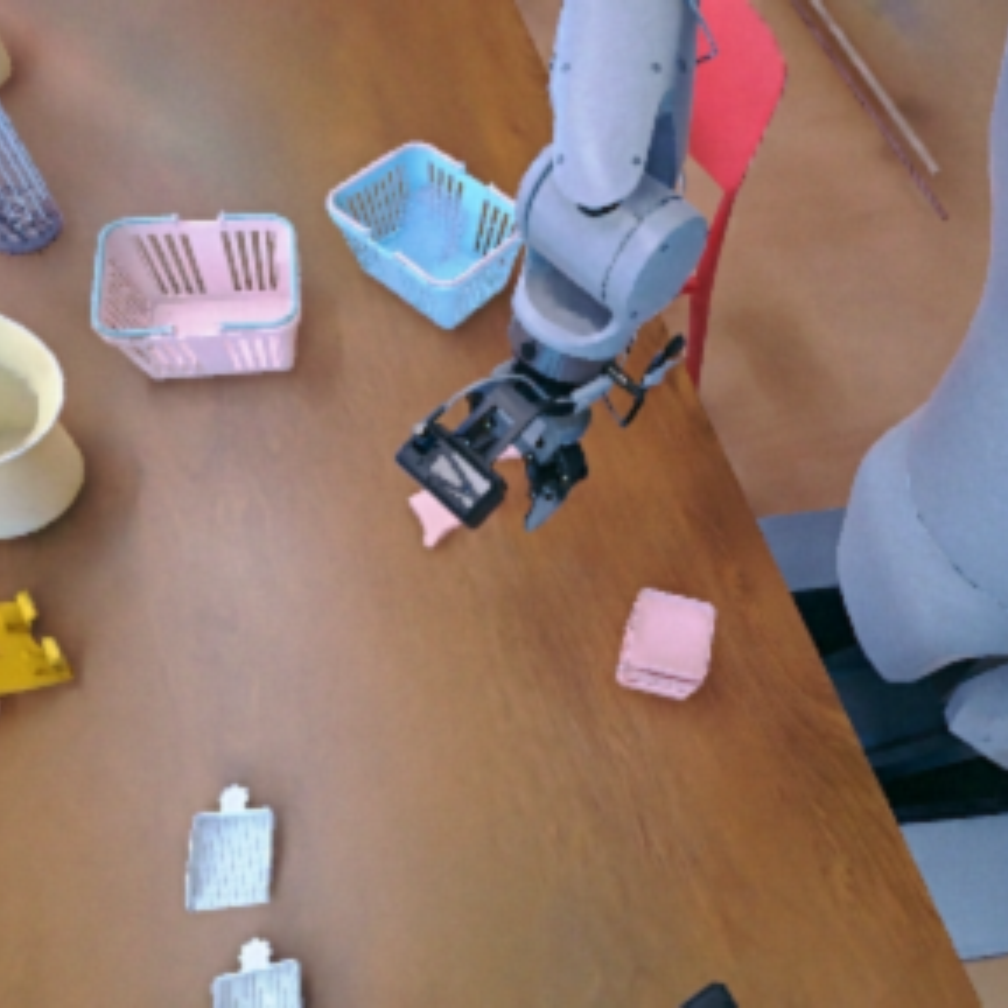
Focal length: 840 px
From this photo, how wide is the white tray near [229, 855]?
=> ~2.2 inches
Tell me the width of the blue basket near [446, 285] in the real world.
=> ~6.6 inches
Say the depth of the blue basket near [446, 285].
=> ~29.2 inches
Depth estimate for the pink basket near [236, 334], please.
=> ~27.2 inches
